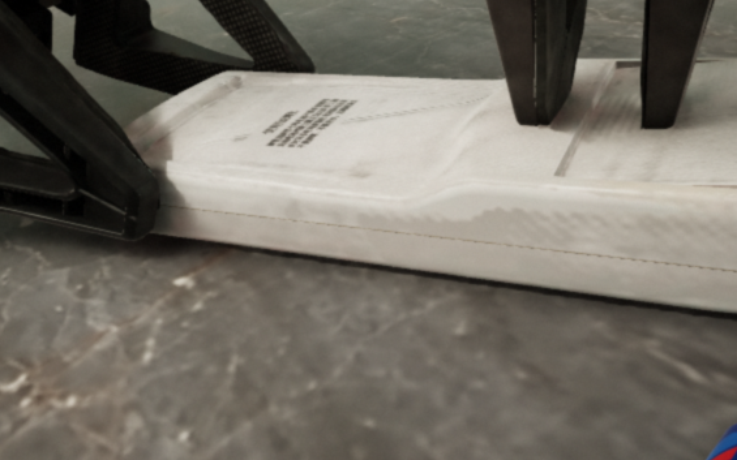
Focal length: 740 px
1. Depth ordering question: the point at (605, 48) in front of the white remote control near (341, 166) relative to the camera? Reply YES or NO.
NO.
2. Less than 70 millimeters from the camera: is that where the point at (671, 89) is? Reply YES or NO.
NO.
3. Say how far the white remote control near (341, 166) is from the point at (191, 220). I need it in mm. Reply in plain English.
The white remote control near (341, 166) and the point at (191, 220) are 34 millimeters apart.
